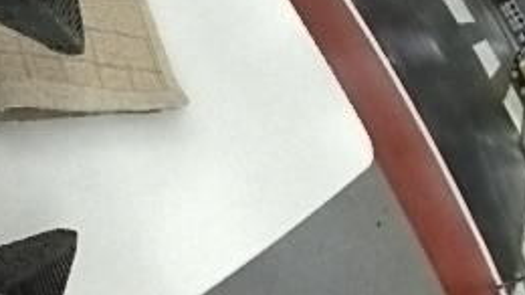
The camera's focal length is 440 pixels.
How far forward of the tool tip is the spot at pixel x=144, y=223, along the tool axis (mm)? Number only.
86
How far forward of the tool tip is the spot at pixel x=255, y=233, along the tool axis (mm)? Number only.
154
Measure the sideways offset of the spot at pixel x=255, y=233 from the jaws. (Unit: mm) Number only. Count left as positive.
-72
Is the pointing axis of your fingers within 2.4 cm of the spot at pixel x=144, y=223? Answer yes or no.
no
